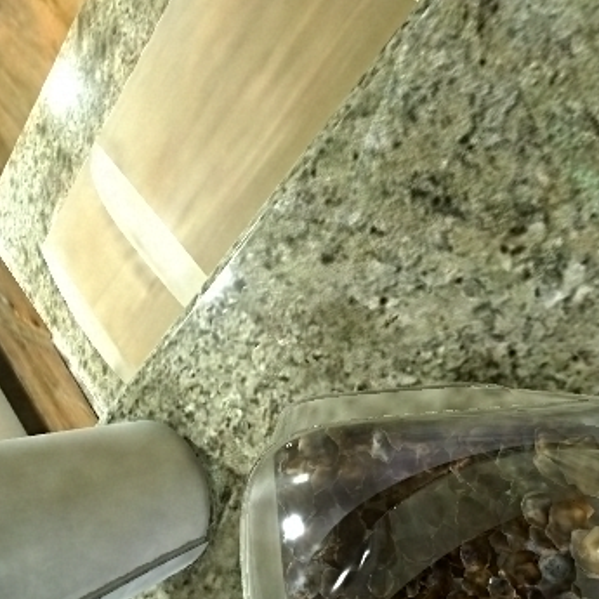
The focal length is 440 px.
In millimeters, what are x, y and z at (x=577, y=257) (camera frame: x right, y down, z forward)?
(148, -17, 257)

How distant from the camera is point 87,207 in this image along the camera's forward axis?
55.1cm

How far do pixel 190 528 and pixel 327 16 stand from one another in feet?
1.467

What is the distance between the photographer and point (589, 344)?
24.7 cm

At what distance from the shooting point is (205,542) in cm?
32.0

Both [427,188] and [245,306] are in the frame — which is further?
[245,306]

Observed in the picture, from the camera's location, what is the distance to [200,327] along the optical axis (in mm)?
356

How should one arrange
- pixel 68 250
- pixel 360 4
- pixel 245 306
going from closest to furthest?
pixel 245 306
pixel 360 4
pixel 68 250

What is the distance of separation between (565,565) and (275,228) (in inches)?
10.44

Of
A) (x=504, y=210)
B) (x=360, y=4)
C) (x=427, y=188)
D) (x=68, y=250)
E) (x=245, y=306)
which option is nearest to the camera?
(x=504, y=210)

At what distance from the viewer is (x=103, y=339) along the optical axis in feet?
1.699

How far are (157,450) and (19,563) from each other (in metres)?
0.127

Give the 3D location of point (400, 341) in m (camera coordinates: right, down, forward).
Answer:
(0.063, 0.031, 0.288)

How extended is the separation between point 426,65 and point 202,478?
32.3cm

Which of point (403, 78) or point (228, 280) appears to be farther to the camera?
point (228, 280)

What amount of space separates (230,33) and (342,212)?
0.899 feet

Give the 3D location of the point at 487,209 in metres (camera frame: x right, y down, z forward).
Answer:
(0.107, -0.047, 0.280)

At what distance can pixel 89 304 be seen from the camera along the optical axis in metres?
0.534

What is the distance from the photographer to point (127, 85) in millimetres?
541

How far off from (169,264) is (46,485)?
295 millimetres

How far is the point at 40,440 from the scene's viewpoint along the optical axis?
264 millimetres

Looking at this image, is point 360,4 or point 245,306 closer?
point 245,306

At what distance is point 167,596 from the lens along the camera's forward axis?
0.335m
